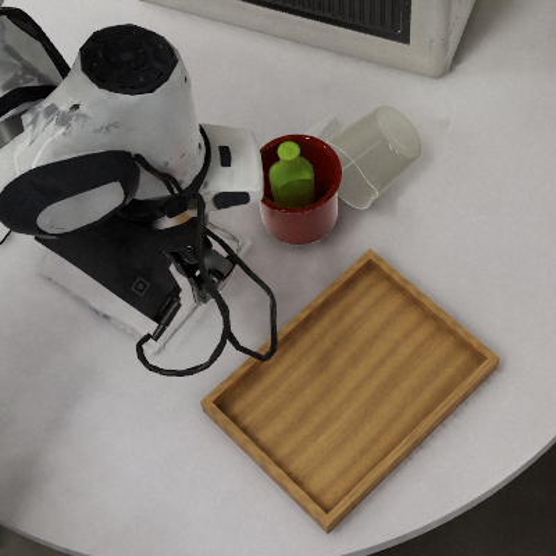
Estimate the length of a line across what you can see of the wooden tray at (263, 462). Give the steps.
Physical size ≈ 15.3 cm
Endpoints: (207, 406), (321, 519)
Size in pixels = √((321 − 207)² + (519 − 406)²) = 161 px
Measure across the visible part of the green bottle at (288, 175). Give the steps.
Physical size ≈ 4.3 cm
Endpoints: (269, 175), (313, 175)
Size in pixels = 313 − 269 = 44 px
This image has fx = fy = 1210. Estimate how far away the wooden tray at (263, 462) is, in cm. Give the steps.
Distance from the camera = focal length × physical size / size in pixels = 1210 × 15.3 / 161 = 115.0 cm
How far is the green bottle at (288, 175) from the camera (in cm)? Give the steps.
Distance from the camera = focal length × physical size / size in pixels = 1210 × 4.3 / 44 = 118.2 cm
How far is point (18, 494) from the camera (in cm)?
114.1
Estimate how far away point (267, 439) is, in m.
1.138
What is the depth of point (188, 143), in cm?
93.3
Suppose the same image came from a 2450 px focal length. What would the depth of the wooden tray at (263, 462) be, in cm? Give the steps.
Distance from the camera = focal length × physical size / size in pixels = 2450 × 15.3 / 161 = 232.8 cm
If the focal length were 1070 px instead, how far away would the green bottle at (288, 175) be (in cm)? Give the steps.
Distance from the camera = focal length × physical size / size in pixels = 1070 × 4.3 / 44 = 104.6 cm
